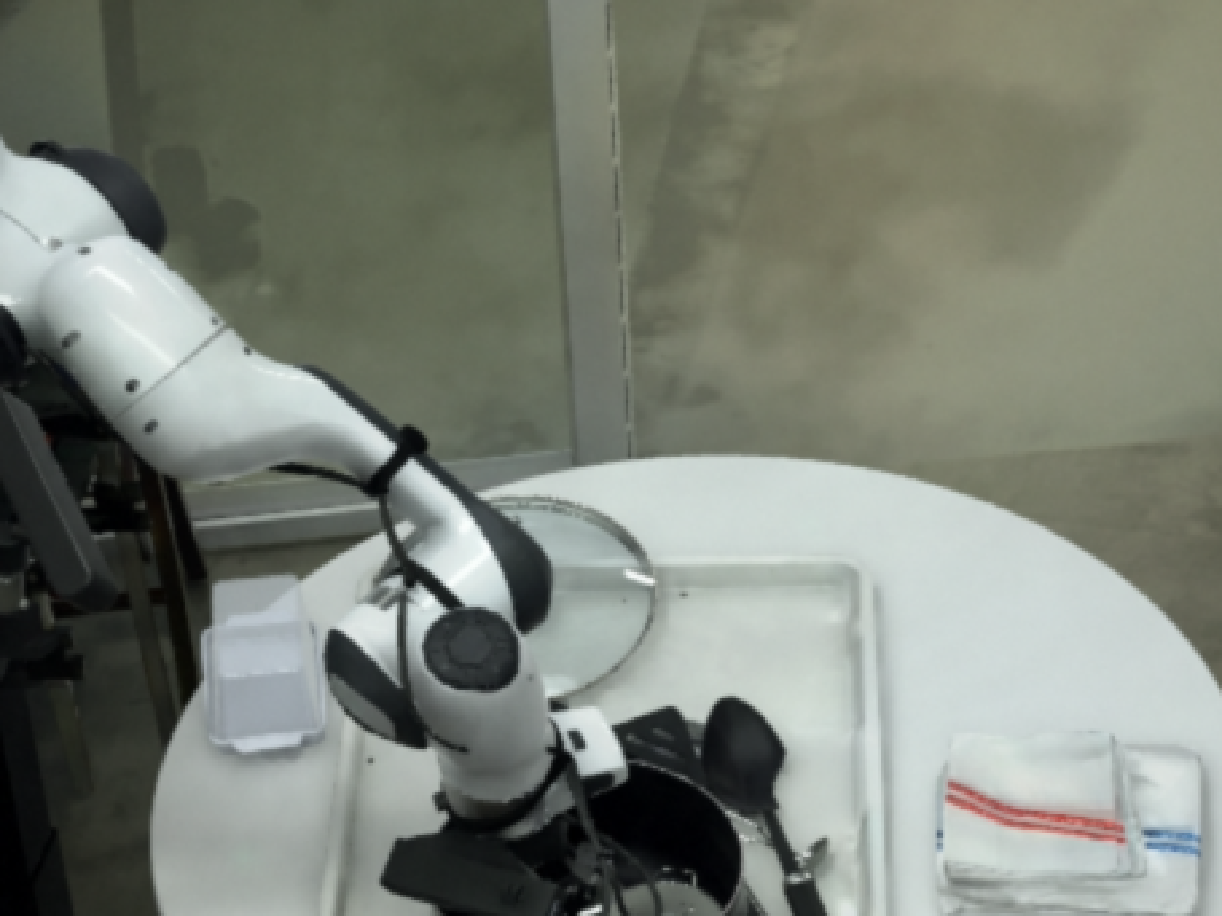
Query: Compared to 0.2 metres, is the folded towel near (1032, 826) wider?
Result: nope
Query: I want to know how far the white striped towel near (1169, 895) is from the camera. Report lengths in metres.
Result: 3.06
